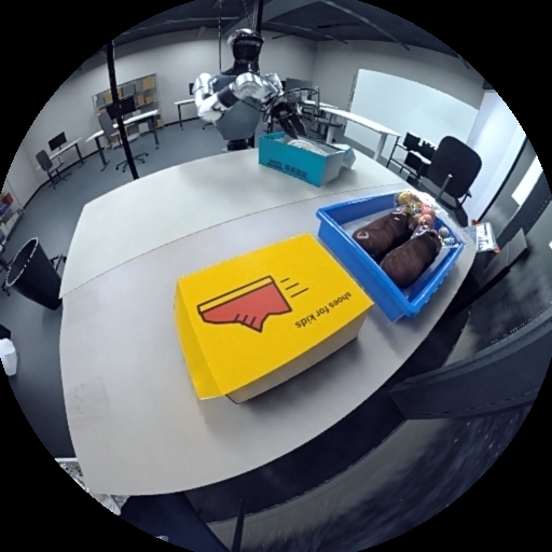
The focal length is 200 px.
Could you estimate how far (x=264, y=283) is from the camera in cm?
22.5

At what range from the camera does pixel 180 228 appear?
37.6 cm

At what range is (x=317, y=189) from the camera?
0.501m

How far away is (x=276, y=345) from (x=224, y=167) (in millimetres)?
571

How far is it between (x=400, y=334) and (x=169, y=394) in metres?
0.361

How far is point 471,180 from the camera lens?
3.292 ft

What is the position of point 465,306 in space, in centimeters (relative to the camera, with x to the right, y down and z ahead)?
(117.2, 19.0, 81.8)

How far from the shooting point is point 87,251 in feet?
1.058

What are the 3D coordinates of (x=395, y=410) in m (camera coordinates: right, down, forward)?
(0.538, 0.606, 0.636)

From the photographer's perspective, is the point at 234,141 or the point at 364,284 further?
the point at 234,141

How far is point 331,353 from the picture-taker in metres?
0.252

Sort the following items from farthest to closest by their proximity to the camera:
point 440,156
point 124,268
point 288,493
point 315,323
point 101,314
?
point 440,156 → point 288,493 → point 124,268 → point 101,314 → point 315,323

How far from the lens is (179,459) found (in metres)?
0.152

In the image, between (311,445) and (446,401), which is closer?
(446,401)

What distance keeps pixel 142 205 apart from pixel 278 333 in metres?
0.491

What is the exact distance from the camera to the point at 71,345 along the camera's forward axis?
0.668ft

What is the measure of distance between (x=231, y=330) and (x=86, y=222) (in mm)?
593

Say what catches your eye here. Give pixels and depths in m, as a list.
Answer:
- yellow box [307, 314]: 0.206 m
- brown shoe [398, 270]: 0.275 m
